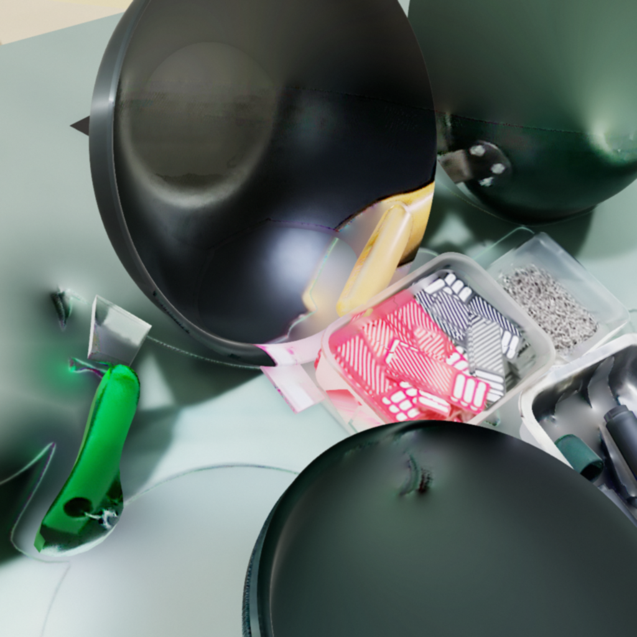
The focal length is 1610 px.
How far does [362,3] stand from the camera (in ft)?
4.295

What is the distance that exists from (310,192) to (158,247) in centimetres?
16.9

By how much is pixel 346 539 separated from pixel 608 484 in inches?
10.87

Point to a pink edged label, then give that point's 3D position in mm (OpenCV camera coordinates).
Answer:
(299, 381), at (-15, 49, 1246)

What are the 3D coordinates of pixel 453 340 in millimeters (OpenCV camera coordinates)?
(109, 18, 1295)

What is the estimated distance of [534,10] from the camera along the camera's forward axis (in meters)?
1.331

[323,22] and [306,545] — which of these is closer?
[306,545]

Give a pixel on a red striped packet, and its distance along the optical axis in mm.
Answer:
(454, 376), 1259 mm

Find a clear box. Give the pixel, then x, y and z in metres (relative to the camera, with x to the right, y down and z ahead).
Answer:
(328, 380), at (0.007, 0.048, 1.243)

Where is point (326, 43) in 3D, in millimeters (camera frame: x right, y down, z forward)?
(6, -229, 1338)

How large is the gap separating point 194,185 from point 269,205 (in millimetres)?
82

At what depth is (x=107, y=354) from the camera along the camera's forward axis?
3.843 feet

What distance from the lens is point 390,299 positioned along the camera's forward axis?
129.1cm

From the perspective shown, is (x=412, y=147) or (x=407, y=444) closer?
(x=407, y=444)

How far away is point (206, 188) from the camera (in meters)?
1.291

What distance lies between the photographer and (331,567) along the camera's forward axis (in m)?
1.120

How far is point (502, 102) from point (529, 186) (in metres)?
0.085

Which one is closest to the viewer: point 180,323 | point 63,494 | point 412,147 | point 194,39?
point 63,494

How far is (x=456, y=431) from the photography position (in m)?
1.138

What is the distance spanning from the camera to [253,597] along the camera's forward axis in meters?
1.010
